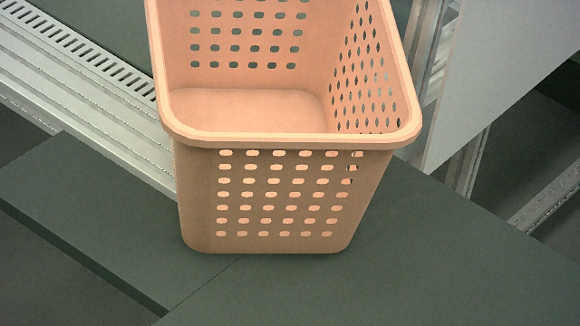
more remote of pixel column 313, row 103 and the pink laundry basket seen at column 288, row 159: pixel column 313, row 103
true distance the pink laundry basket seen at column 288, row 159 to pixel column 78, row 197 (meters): 0.26
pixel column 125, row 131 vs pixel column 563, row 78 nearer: pixel column 125, row 131
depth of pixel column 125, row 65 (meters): 2.16
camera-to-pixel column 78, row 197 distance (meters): 1.98
